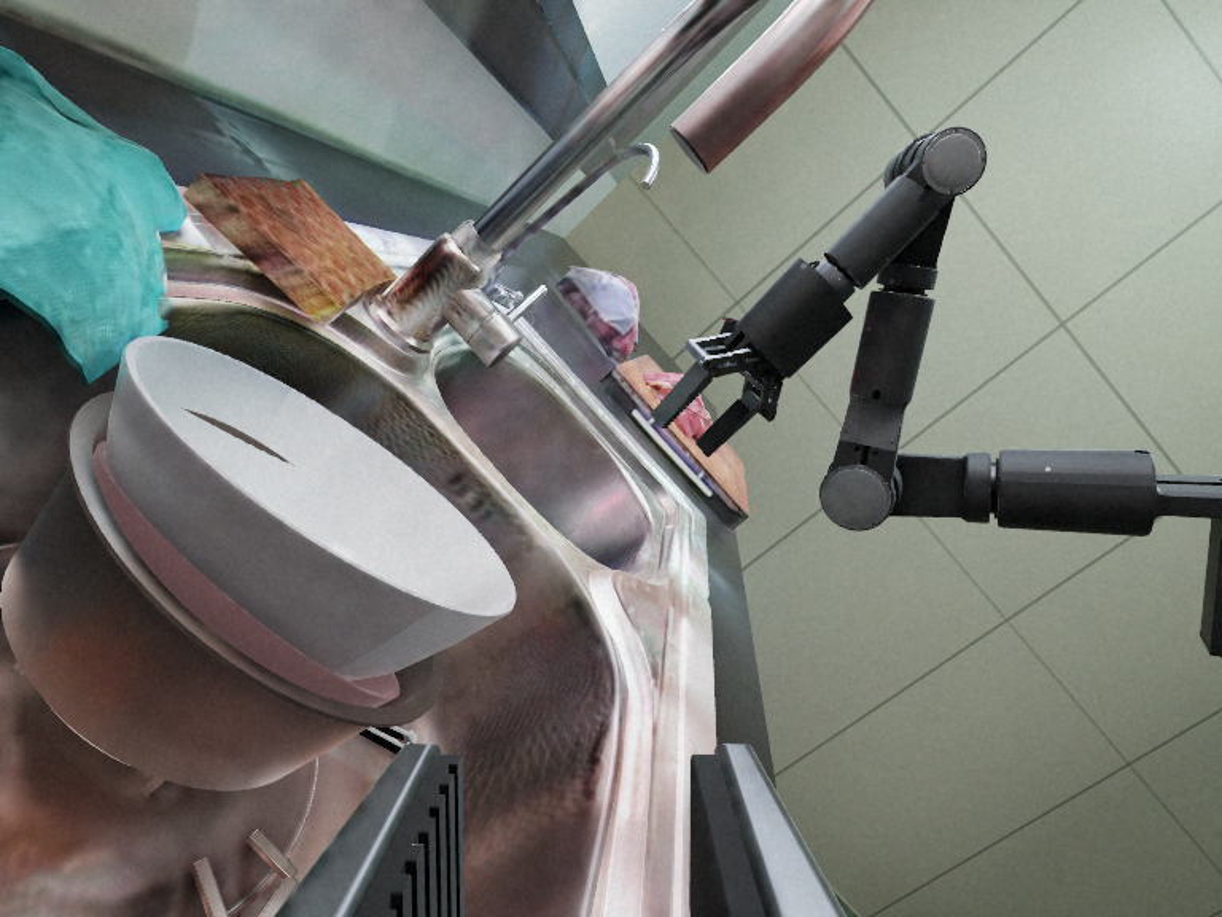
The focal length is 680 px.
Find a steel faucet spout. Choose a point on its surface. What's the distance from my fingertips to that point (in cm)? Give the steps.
Where the fingertips would meet: at (576, 836), depth ≈ 8.2 cm
Steel faucet spout: at (797, 43), depth ≈ 24.5 cm
Forward = object depth - fingertip depth = 24.5 - 8.2 = 16.3 cm
Right of the fingertips ≈ 7.1 cm
Down from the fingertips ≈ -19.4 cm
Distance = √(forward² + right² + down²) = √(16.3² + 7.1² + (-19.4)²) = 26.3 cm
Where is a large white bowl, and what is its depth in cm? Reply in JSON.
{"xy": [412, 578], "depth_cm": 38.7}
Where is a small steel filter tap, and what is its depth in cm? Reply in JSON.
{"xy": [578, 187], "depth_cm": 55.2}
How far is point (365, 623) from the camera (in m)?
0.251
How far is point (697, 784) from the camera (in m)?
0.076
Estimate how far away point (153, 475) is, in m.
0.232
